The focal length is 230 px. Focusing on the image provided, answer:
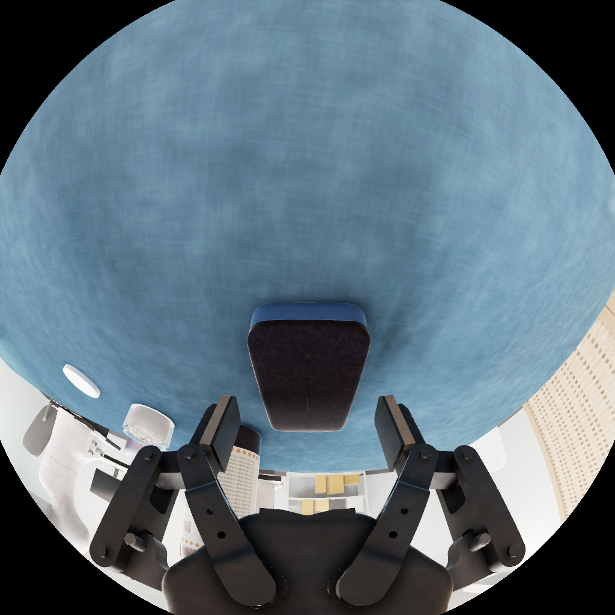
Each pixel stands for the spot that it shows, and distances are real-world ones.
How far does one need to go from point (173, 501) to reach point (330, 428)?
0.380 feet

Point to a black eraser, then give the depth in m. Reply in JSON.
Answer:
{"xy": [322, 357], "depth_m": 0.099}

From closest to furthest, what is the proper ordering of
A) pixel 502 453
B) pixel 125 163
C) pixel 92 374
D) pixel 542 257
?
1. pixel 125 163
2. pixel 542 257
3. pixel 92 374
4. pixel 502 453

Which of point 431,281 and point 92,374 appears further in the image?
point 92,374

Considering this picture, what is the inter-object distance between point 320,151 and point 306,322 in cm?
6.6

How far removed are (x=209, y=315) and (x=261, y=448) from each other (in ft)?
0.718

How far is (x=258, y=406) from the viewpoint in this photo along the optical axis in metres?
0.170

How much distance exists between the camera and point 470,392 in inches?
6.75

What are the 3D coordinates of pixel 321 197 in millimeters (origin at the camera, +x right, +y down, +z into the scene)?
(5, -40, 77)

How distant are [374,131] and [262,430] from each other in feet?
0.790

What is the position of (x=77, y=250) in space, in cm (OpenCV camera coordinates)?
(-13.2, -3.3, 8.2)

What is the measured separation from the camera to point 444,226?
0.081 meters

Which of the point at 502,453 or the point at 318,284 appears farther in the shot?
the point at 502,453

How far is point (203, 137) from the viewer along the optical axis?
0.199 ft

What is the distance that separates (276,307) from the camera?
0.335 feet

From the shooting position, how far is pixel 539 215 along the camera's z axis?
0.070m

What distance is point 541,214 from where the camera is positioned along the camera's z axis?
0.069 metres

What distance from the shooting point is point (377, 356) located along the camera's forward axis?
13.1cm
